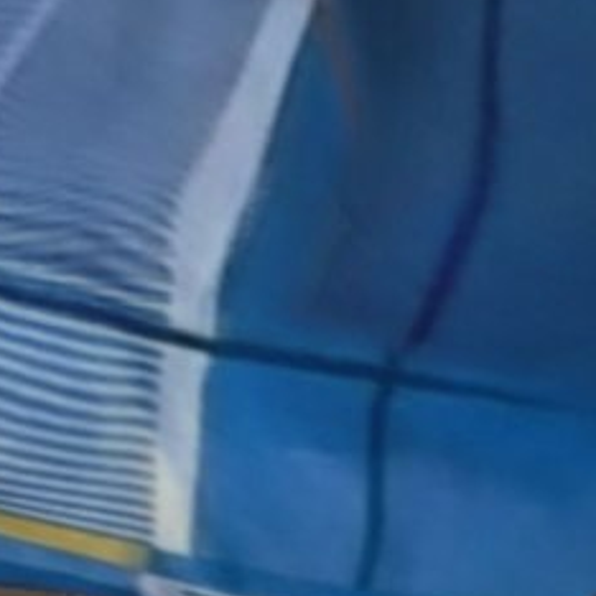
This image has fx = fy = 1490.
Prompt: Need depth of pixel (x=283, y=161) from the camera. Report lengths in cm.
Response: Around 28.0 cm

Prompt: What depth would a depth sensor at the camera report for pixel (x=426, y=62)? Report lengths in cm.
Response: Around 29.1 cm

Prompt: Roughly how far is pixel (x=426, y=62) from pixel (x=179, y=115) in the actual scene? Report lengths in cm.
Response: Around 4.9 cm

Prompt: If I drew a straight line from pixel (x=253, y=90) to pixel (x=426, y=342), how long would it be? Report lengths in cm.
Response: Around 6.0 cm

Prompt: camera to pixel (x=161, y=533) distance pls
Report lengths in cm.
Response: Around 28.6 cm

